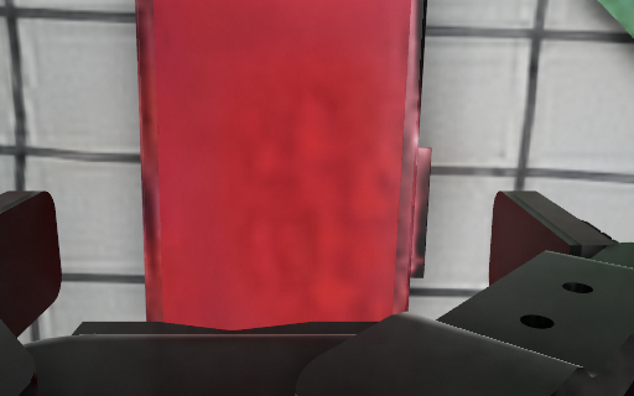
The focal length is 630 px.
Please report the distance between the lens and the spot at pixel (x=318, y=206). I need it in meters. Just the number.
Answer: 0.167
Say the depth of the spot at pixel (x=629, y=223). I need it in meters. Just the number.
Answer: 0.181
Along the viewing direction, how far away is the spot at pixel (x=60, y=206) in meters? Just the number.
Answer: 0.183
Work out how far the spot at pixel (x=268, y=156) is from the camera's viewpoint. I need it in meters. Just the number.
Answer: 0.164
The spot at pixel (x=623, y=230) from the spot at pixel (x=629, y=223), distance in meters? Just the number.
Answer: 0.003
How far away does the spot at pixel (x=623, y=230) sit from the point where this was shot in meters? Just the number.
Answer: 0.182
